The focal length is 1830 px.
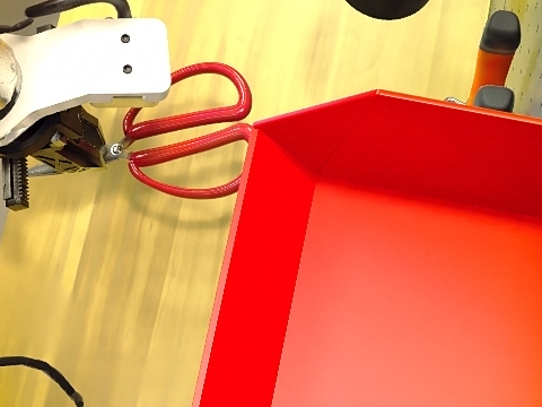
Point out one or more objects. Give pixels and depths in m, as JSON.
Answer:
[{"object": "red handled scissors", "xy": [218, 115], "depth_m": 1.177}]

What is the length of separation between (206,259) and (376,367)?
685 millimetres

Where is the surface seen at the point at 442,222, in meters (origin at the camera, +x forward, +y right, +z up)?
(0.564, 0.053, -0.006)

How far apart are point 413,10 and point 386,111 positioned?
555 millimetres

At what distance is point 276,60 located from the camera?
4.200 ft

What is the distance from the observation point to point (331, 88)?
50.14 inches

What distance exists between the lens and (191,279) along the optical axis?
1.222 meters

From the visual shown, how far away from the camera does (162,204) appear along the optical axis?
1.240 m

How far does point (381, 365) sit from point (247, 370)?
42 mm

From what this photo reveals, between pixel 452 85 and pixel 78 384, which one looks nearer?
pixel 78 384

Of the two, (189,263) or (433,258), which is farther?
(189,263)

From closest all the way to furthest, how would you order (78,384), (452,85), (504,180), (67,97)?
(504,180)
(67,97)
(78,384)
(452,85)

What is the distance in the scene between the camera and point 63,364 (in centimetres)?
119.9

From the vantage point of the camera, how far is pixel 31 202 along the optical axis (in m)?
1.239

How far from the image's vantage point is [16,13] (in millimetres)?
1951

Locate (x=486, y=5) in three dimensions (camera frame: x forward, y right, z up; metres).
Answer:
(1.299, 0.153, 0.141)

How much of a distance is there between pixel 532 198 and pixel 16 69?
21.82 inches

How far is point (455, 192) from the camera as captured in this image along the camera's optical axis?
0.559 meters
